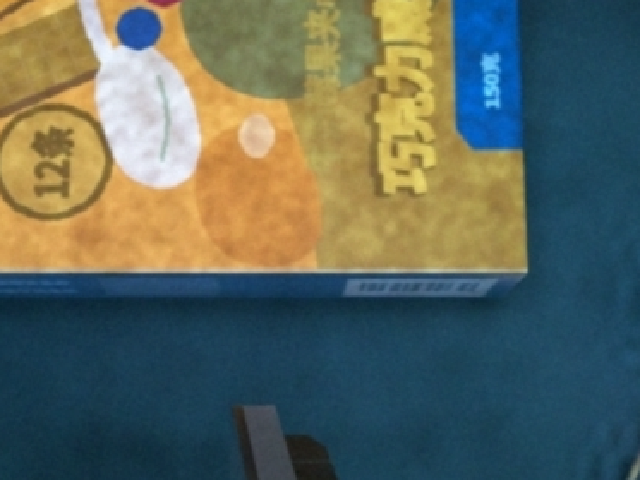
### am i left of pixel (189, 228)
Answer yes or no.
yes

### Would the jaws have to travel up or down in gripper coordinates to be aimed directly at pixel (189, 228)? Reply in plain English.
For pointing at pixel (189, 228), the required vertical shift in the gripper frame is up.

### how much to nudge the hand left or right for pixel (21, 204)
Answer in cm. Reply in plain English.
Laterally, pixel (21, 204) lies away from the gripper tips by 1.9 centimetres left.

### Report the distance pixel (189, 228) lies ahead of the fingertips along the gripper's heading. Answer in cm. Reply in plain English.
Along the tool axis, pixel (189, 228) sits beyond the tool tip by 5.8 centimetres.

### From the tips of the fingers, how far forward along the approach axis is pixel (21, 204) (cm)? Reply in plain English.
For the fingertips to be even with pixel (21, 204), the arm must advance 6.3 centimetres.

